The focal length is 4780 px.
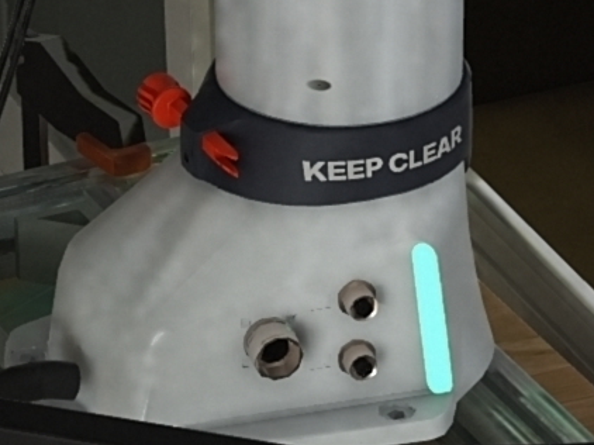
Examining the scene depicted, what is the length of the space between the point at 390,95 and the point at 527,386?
18.5 centimetres

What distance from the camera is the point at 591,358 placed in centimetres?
240.9

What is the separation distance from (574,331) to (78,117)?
0.274 m

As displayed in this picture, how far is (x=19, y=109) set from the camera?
3942mm

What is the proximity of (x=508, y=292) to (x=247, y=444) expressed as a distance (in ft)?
2.641

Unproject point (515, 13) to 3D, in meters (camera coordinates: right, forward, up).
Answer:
(0.133, 2.903, 0.127)

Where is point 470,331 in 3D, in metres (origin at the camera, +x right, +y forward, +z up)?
(0.079, 2.161, -0.049)

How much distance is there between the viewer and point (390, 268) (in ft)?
6.912

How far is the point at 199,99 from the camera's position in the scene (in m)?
2.119

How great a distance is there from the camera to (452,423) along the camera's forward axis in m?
2.211

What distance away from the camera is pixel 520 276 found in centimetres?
247.5

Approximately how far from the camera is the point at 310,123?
6.840ft

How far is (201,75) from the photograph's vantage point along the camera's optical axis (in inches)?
137.74

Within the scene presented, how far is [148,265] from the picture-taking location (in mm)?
2107

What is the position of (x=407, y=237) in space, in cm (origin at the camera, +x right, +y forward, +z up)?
(4.9, 210.4, -0.7)
